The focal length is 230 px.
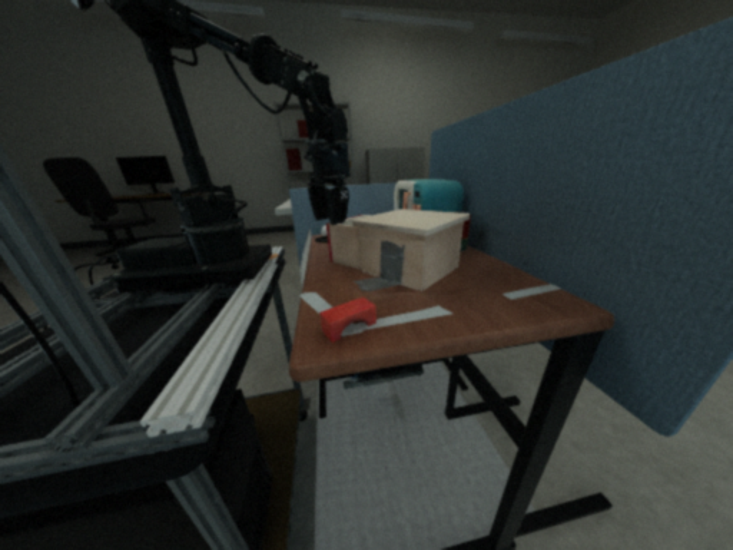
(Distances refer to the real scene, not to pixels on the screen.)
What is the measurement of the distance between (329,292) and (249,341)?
132mm

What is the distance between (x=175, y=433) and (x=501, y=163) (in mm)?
599

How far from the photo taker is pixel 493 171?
472mm

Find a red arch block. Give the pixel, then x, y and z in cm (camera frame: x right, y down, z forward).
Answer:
[329,320], at (-4.0, 5.0, 25.5)

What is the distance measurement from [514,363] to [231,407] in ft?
3.799

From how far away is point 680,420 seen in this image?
0.803ft

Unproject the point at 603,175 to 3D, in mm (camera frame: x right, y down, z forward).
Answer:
(294, -124, 288)

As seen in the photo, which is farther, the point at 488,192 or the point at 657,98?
the point at 488,192

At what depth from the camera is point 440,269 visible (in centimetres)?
39.2

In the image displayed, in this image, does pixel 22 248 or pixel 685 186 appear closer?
pixel 22 248

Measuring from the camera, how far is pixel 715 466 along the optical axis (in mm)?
682

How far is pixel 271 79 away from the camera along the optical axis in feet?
0.959

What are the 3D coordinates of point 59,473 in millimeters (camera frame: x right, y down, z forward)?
(-242, 156, 183)

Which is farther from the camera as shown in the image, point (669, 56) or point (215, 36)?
point (215, 36)

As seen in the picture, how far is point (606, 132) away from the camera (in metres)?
0.280

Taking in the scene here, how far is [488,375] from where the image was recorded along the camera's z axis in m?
1.018

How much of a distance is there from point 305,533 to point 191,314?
2.184ft

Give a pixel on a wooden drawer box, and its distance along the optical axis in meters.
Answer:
(431, 252), 0.354 meters

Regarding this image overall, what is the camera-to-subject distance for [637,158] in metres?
0.255
